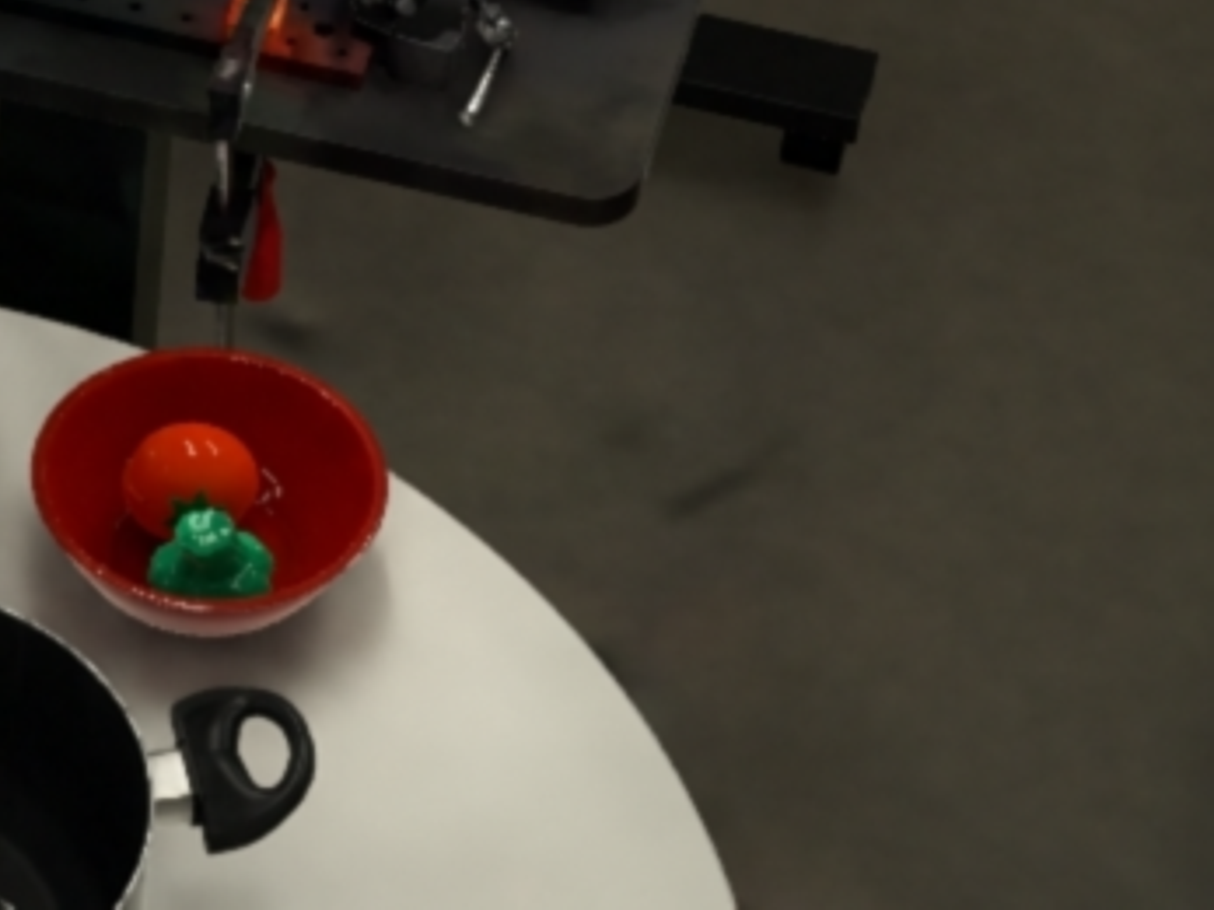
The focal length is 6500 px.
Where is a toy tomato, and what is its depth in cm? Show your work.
Location: (152, 481)
Opposite edges: (126, 496), (251, 461)
Size in the image = sqrt((251 - 126)^2 + (496 - 461)^2) = 130 px
Physical size: about 5.9 cm
Depth = focal length * physical size / size in the image = 6500 * 5.9 / 130 = 295.0 cm
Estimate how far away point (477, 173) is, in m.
3.03
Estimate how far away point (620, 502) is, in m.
4.04
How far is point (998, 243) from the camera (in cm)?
422.6
